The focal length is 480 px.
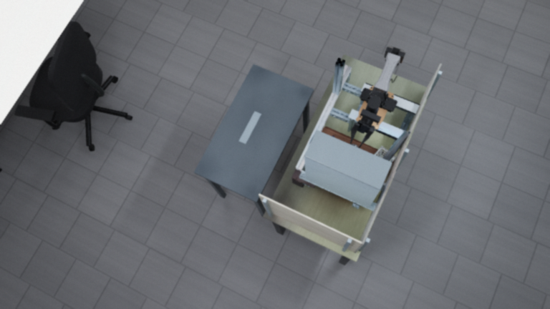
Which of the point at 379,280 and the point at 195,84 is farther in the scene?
the point at 195,84

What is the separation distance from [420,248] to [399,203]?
34.3cm

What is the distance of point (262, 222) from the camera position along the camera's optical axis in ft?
11.467

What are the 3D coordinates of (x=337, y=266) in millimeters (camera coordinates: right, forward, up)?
(438, 3368, -784)

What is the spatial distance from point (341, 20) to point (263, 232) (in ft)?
6.047

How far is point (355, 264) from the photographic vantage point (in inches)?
132.42

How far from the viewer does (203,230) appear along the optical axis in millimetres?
3508

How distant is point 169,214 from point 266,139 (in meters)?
1.121

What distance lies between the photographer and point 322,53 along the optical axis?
152.21 inches

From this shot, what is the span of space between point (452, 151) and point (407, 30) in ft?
3.487

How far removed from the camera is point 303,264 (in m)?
3.388

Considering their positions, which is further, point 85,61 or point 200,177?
point 200,177

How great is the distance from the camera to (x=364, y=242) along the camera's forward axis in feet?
7.645

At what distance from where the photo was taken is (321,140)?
2234 millimetres

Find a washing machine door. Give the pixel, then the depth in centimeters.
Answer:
(396, 144), 234.9 centimeters

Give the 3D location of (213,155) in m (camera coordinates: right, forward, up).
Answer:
(-0.372, 2.894, -0.006)

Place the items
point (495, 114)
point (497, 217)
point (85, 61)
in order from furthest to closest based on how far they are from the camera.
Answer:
point (495, 114)
point (497, 217)
point (85, 61)

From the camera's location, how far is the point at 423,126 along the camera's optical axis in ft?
11.899
